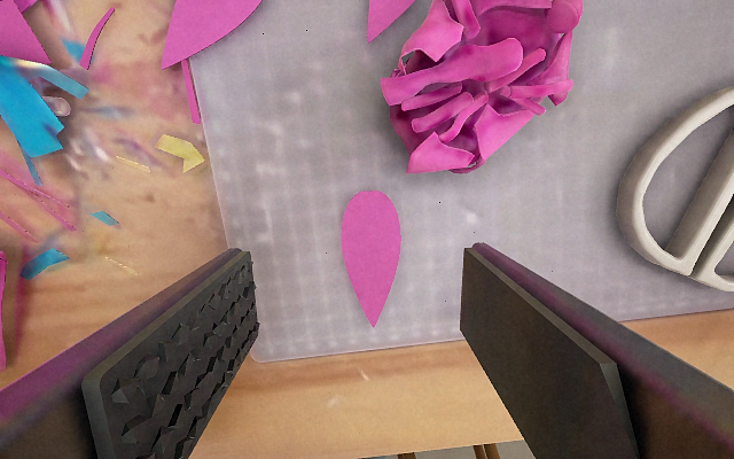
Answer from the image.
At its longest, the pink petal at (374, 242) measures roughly 64 millimeters.
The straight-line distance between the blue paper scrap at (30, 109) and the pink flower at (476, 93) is 164 millimeters.
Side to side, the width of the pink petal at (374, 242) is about 25 millimeters.
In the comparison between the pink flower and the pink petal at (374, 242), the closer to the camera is the pink flower.
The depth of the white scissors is 137 millimeters.
